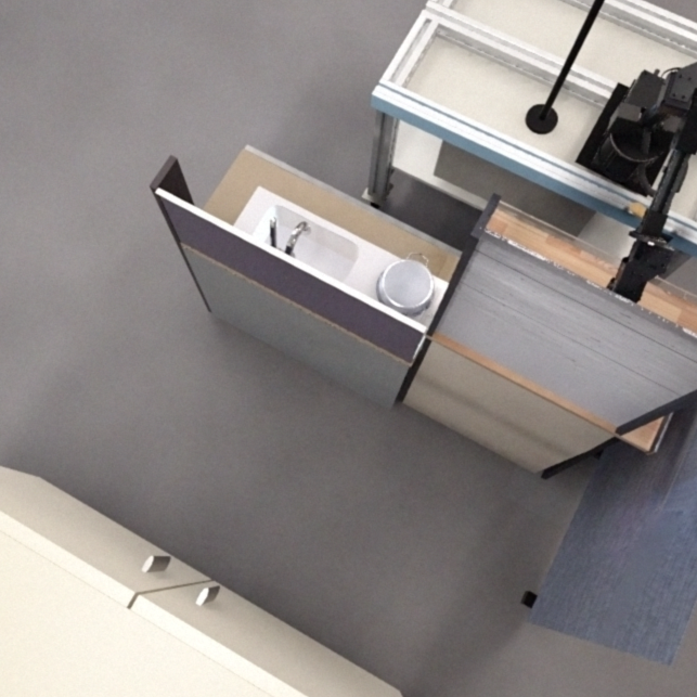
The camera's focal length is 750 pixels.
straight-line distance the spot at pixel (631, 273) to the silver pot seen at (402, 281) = 0.4 metres
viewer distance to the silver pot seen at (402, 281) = 1.2 metres
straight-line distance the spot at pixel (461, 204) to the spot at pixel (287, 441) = 0.7 metres
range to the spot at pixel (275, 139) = 1.9 metres
